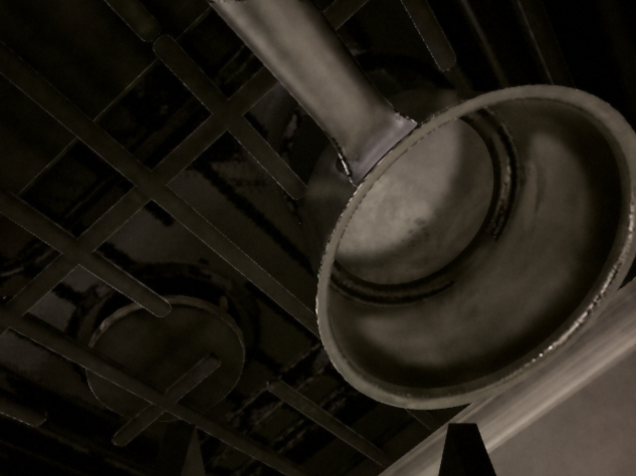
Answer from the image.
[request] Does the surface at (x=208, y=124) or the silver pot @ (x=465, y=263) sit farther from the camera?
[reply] the silver pot @ (x=465, y=263)
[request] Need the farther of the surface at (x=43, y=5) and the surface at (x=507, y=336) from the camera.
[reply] the surface at (x=507, y=336)
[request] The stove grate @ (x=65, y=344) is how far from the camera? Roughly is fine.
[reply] 24 cm
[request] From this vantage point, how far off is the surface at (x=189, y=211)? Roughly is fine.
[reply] 22 cm
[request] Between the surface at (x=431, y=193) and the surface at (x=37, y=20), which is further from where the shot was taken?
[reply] the surface at (x=431, y=193)
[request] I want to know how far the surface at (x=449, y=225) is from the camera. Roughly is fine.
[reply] 27 cm
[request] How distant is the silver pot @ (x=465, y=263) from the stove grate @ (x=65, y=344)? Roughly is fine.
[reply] 24 cm
